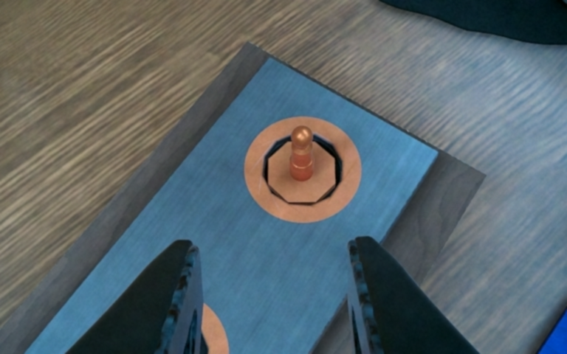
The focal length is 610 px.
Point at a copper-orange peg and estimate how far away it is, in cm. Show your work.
Position in the image: (314, 169)
Endpoints: (279, 148), (326, 194)
Apparent size = √((326 - 279)² + (194 - 148)²) = 66 px
Physical size ≈ 2.1 cm
Depth = focal length × physical size / apparent size = 610 × 2.1 / 66 = 19.4 cm
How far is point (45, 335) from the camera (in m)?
0.166
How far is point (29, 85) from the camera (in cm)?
26.6
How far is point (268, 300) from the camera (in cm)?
16.9
